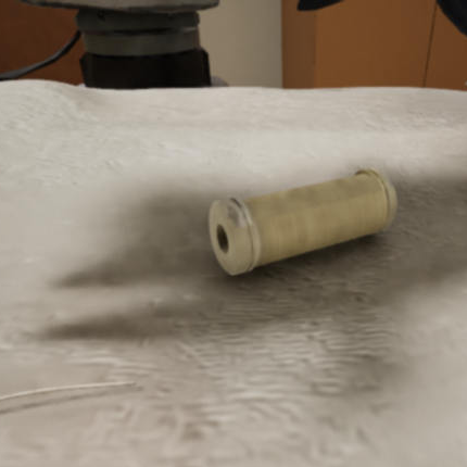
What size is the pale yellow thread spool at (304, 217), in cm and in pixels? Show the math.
Physical span ≈ 5.3 cm
Endpoints: (211, 241), (396, 195)
Span in pixels = √((396 − 211)² + (241 − 195)²) = 191 px
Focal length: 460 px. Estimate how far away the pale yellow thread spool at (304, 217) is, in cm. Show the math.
Distance = focal length × physical span ÷ span in pixels = 460 × 5.3 ÷ 191 = 12.8 cm
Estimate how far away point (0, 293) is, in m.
0.101
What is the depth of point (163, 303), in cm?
10.8
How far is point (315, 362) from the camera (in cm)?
9.1
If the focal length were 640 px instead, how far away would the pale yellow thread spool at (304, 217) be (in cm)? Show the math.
Distance = focal length × physical span ÷ span in pixels = 640 × 5.3 ÷ 191 = 17.8 cm
